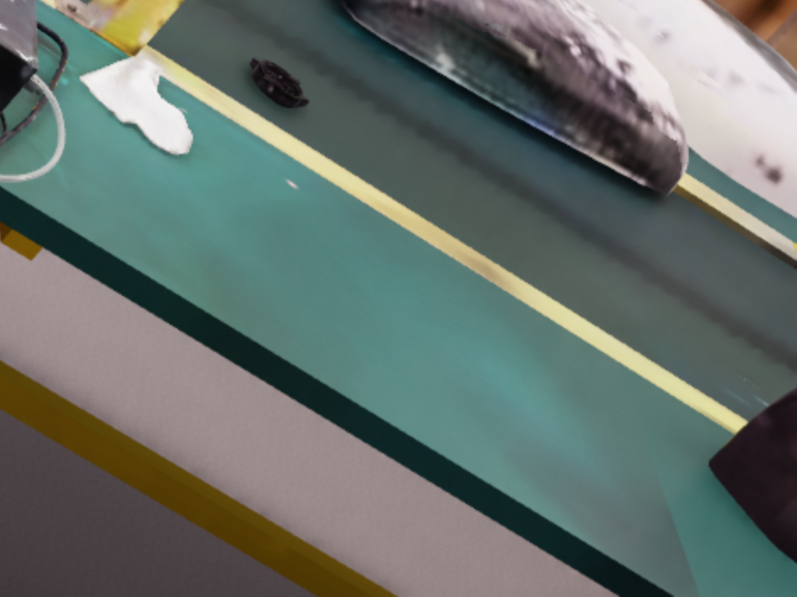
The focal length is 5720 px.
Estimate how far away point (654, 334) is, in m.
5.04
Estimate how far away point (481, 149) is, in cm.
512.5
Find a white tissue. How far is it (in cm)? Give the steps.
Position in the image: (127, 76)
Endpoints: (110, 64), (190, 145)
Size in pixels = √((190 - 110)² + (145 - 64)²) = 114 px
Actual size ≈ 9.5 cm
Distance from the camera = focal length · actual size / size in pixels = 5720 · 9.5 / 114 = 476.7 cm
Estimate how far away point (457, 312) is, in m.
4.75
